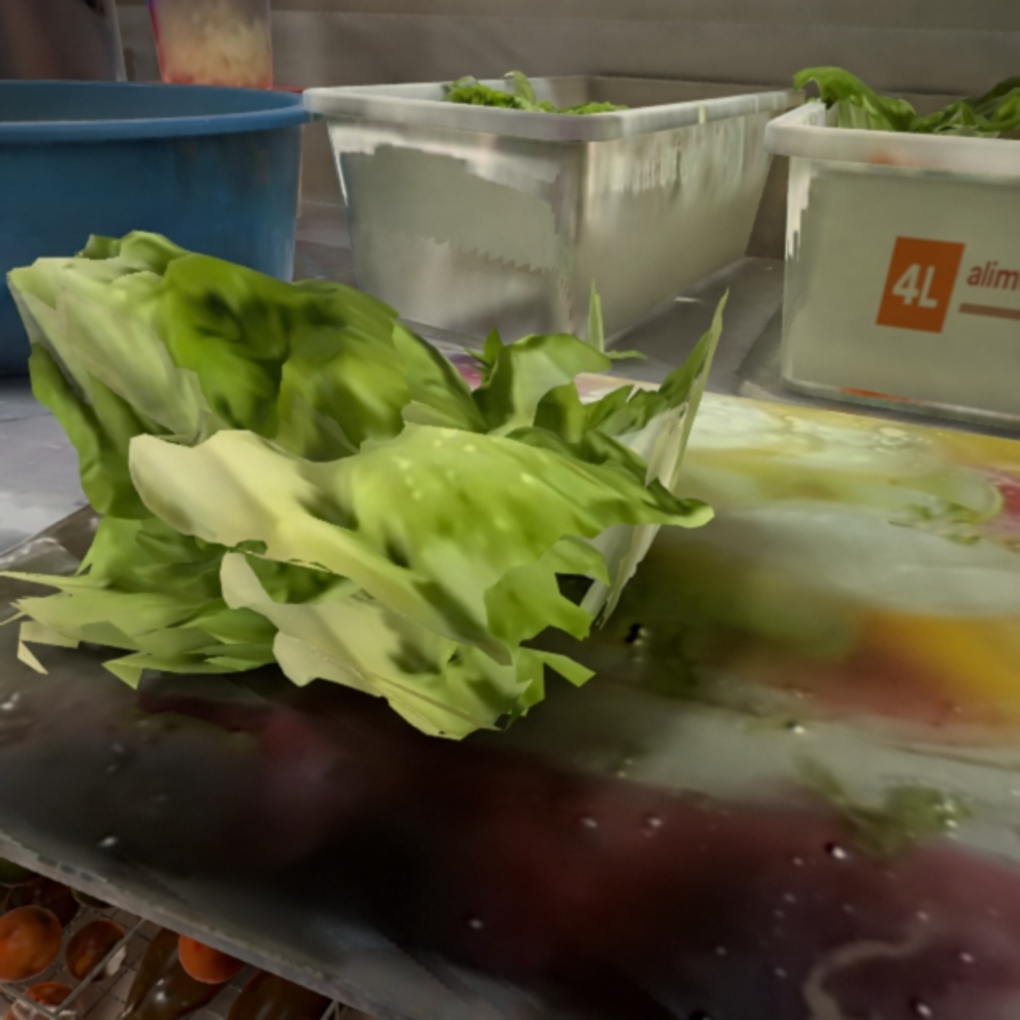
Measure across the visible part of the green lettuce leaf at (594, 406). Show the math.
Actual span ≈ 6.5 cm
Edge pixels: (486, 424), (704, 389)
Span in the image = √((704 - 486)² + (424 - 389)²) = 221 px
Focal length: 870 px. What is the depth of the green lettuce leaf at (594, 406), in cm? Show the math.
Depth = focal length × actual span / span in the image = 870 × 6.5 / 221 = 25.6 cm
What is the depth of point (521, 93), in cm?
58.0
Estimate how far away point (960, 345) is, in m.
0.368
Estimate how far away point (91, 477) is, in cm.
20.6
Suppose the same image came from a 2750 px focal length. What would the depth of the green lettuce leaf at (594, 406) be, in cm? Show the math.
Depth = focal length × actual span / span in the image = 2750 × 6.5 / 221 = 80.9 cm
